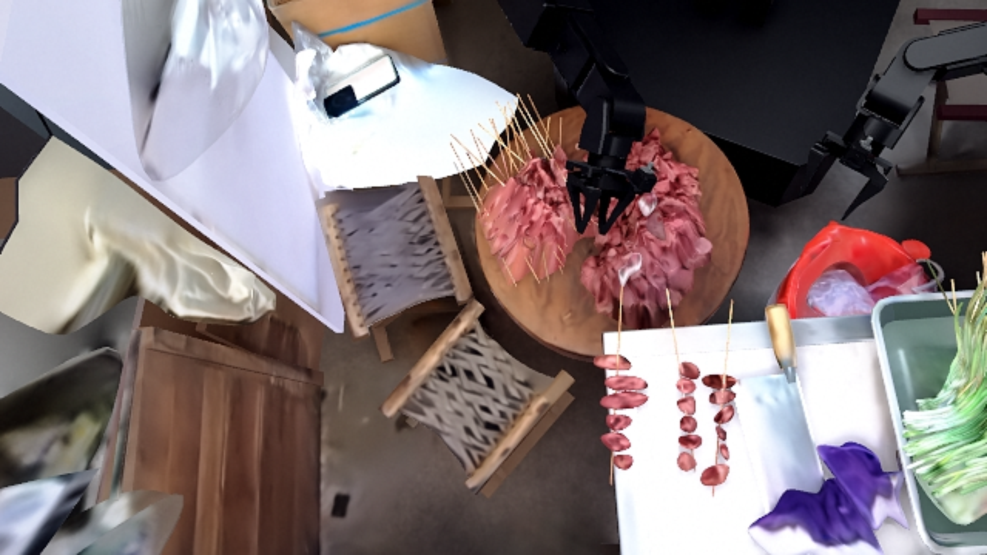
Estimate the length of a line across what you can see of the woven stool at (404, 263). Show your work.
Real size ≈ 24.5 cm
Edges: (336, 282), (457, 249)
Apparent size = √((457 − 336)² + (282 − 249)²) = 125 px
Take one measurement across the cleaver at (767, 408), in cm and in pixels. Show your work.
Real size ≈ 9.6 cm
Edges: (738, 415), (804, 401)
Apparent size = √((804 − 738)² + (415 − 401)²) = 67 px
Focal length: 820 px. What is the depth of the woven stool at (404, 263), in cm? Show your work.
Distance = focal length × real size / apparent size = 820 × 24.5 / 125 = 160.7 cm
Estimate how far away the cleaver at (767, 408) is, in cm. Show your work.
Distance = focal length × real size / apparent size = 820 × 9.6 / 67 = 117.5 cm
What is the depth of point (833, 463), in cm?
113.3
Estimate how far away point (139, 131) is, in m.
0.97
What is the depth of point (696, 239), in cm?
140.6
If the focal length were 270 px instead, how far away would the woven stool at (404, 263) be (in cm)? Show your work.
Distance = focal length × real size / apparent size = 270 × 24.5 / 125 = 52.9 cm
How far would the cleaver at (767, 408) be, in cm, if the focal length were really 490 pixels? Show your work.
Distance = focal length × real size / apparent size = 490 × 9.6 / 67 = 70.2 cm
